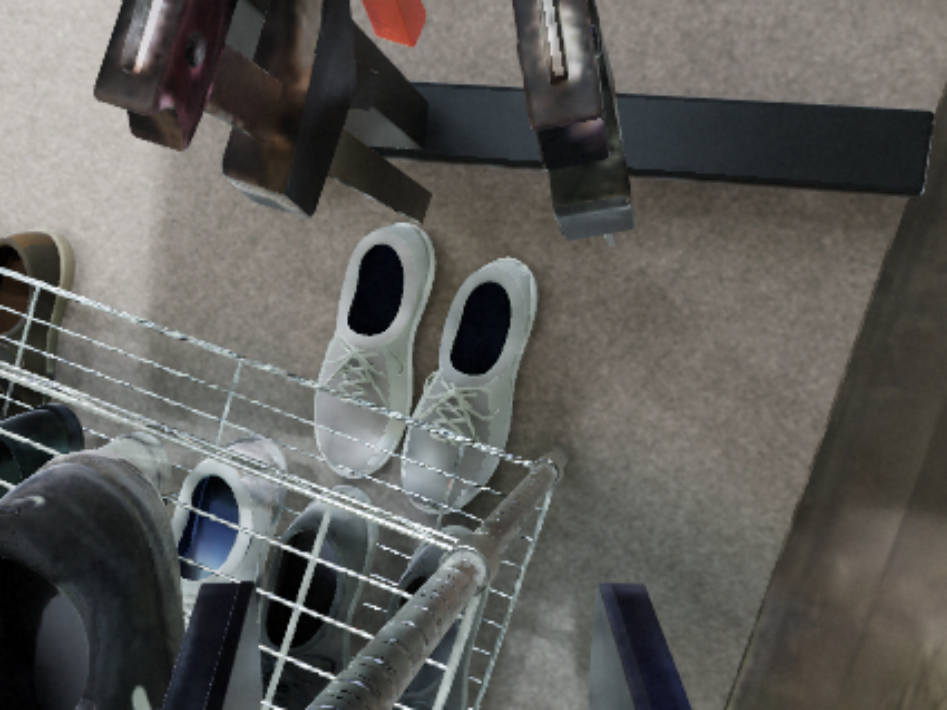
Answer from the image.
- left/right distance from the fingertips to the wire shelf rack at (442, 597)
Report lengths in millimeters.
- 14 mm right
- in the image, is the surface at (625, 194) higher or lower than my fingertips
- higher
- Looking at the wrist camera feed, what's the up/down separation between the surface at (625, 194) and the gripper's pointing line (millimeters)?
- 38 mm up
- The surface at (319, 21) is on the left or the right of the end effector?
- left
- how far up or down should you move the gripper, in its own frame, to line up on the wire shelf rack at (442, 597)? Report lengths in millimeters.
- 160 mm down
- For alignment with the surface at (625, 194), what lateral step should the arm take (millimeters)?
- 59 mm right
